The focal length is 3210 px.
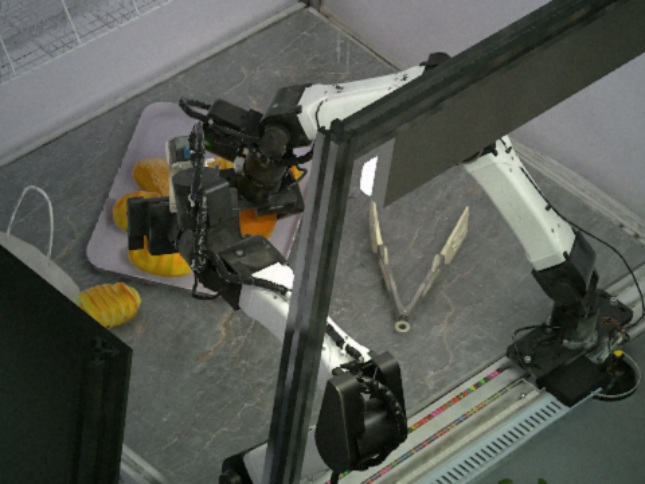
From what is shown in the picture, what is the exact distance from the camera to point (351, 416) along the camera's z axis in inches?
145.31

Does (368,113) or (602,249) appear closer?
(368,113)

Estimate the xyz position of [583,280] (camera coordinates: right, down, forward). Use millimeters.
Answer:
(350, 51, 4289)

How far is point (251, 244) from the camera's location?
3.817 metres

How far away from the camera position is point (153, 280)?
438.5cm

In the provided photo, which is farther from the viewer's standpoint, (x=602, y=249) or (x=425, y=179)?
(x=602, y=249)

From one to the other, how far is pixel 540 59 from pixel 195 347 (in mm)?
1114

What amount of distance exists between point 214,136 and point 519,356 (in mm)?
507

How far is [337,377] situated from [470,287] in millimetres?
819

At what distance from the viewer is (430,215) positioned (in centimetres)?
457.9

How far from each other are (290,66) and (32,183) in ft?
1.590

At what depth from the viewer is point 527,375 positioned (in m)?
4.373

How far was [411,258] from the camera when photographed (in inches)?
177.36

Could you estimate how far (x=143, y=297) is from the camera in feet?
14.369

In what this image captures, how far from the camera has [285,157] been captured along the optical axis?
4.322m

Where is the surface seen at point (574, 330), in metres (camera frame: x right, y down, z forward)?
(0.342, 0.119, 4.349)

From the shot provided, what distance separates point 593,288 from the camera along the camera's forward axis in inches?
171.43

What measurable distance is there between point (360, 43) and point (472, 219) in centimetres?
46.8

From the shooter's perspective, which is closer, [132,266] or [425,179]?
[425,179]

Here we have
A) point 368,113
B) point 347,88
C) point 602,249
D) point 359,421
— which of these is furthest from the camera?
point 602,249

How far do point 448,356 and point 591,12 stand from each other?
3.595 feet

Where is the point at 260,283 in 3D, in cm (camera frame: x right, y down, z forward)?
(-7.3, 4.8, 375.9)

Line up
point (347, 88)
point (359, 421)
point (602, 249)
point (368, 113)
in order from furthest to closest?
point (602, 249) > point (347, 88) > point (359, 421) > point (368, 113)
